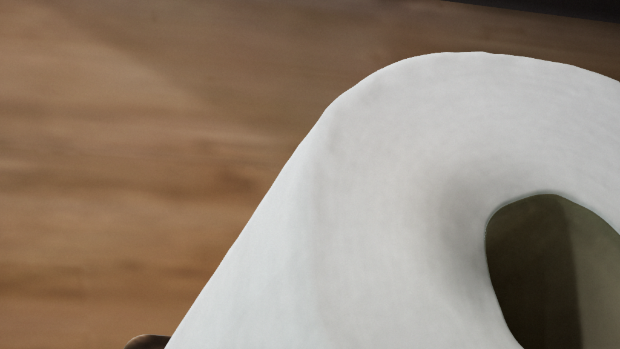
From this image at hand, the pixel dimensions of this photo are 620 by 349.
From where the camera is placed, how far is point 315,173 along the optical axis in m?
0.34

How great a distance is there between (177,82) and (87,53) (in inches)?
4.47

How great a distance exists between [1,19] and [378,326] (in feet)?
5.65

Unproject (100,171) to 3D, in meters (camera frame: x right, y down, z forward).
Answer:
(-0.238, -0.004, 1.921)

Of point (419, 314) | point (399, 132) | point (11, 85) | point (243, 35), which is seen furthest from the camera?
point (243, 35)

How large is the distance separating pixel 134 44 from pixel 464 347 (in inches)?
68.65

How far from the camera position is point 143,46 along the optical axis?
2053 mm

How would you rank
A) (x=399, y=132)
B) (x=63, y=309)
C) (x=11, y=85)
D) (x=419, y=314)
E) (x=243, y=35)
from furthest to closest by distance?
1. (x=243, y=35)
2. (x=11, y=85)
3. (x=63, y=309)
4. (x=399, y=132)
5. (x=419, y=314)

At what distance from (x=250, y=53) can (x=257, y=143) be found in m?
0.14

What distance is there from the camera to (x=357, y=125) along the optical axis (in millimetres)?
357

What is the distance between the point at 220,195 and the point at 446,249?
64.03 inches

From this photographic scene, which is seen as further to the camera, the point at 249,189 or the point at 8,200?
the point at 249,189

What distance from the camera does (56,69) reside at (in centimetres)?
198.1

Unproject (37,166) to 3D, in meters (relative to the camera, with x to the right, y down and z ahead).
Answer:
(-0.305, -0.008, 1.891)

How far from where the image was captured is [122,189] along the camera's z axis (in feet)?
6.29

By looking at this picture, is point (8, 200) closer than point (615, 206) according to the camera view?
No

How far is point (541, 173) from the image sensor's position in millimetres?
371

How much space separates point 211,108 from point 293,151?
112mm

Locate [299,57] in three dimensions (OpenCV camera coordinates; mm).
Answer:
(-13, -148, 2141)

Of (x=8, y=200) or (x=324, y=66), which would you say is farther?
(x=324, y=66)

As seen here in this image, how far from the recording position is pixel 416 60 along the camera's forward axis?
0.38 meters

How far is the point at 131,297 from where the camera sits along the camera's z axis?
72.40 inches

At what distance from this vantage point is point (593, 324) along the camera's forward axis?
38.9 centimetres
